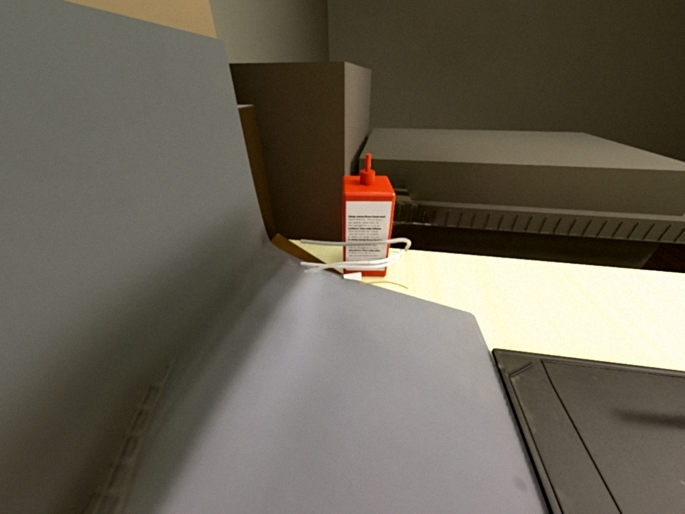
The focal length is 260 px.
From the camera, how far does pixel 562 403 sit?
0.736 feet

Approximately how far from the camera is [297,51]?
1.308m

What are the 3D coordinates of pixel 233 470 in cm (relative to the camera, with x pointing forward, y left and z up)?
(18.6, 7.7, -15.1)

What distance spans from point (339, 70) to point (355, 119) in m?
0.141

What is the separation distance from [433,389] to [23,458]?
0.262m

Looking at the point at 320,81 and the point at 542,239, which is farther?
the point at 542,239

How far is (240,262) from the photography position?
0.322 m

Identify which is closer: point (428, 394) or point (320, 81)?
point (428, 394)

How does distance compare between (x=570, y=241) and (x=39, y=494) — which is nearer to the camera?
(x=39, y=494)

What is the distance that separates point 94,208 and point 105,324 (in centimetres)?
7.1

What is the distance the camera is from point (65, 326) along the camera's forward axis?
5.54 inches

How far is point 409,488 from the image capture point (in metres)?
0.181

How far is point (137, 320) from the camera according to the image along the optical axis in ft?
0.604

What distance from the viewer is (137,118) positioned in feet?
0.584

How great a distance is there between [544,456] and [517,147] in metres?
0.524

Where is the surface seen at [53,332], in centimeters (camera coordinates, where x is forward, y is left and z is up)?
(13.6, 14.9, -3.9)

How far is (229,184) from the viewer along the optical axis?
296 millimetres
